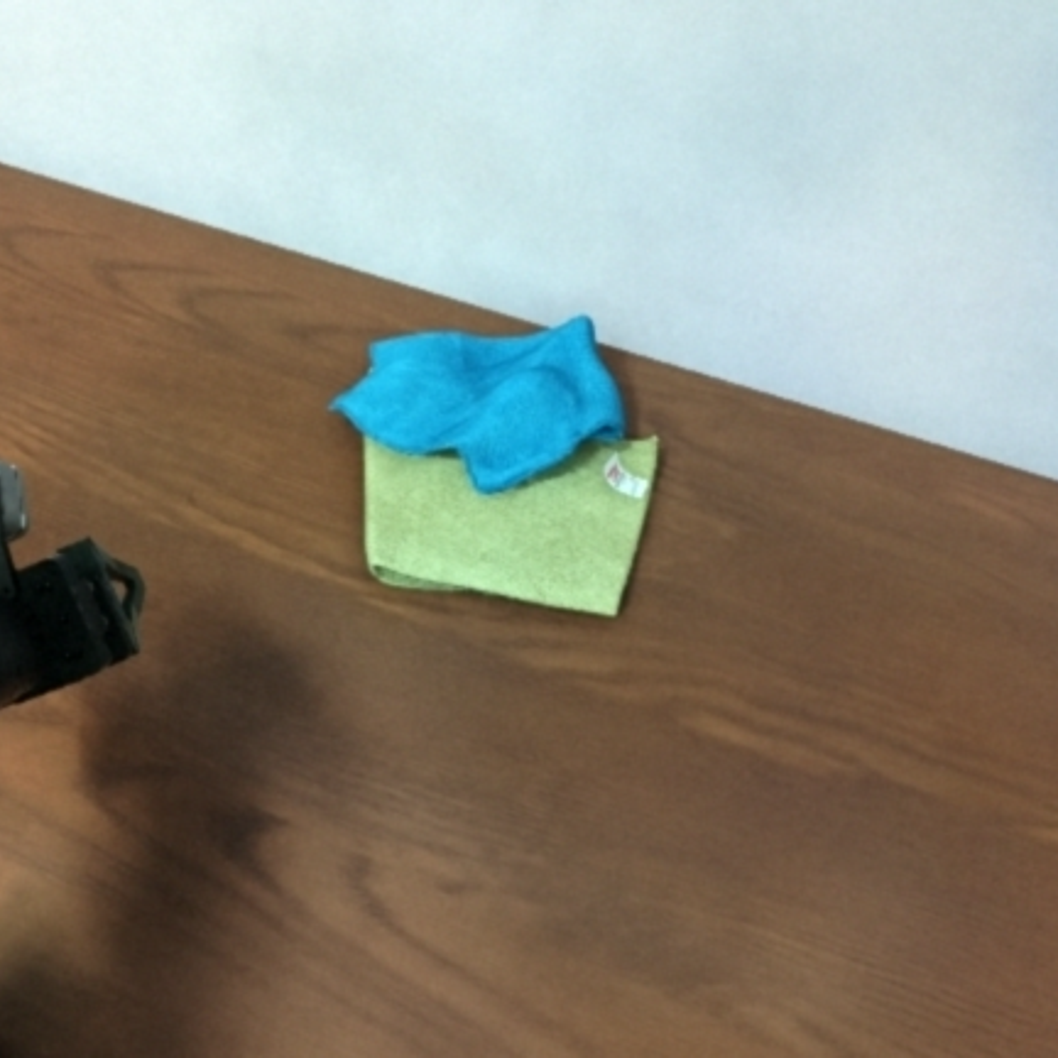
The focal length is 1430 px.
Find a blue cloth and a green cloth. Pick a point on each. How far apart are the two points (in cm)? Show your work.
Blue cloth: pixel (525, 407), depth ≈ 106.1 cm
Green cloth: pixel (554, 522), depth ≈ 101.8 cm
Offset in the image plane ≈ 8.7 cm
Depth offset = 106.1 - 101.8 = 4.3 cm
Distance = √(offset in the image plane² + depth offset²) = √(8.7² + 4.3²) = 9.7 cm
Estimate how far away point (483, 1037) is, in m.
0.758
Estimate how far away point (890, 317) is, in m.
1.055
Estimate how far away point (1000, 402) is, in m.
1.057
